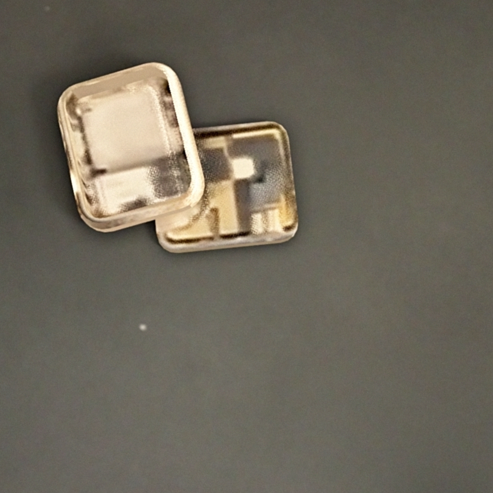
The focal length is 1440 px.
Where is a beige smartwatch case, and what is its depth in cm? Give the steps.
Pixel: (137, 126)
Endpoints: (111, 74), (147, 221)
Apparent size = sqrt((147 - 111)**2 + (221 - 74)**2) = 151 px
Real size ~ 4.0 cm
Distance from the camera = focal length * real size / apparent size = 1440 * 4.0 / 151 = 38.1 cm
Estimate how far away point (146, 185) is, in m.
0.371
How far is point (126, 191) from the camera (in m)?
0.371
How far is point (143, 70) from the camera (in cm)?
37.3
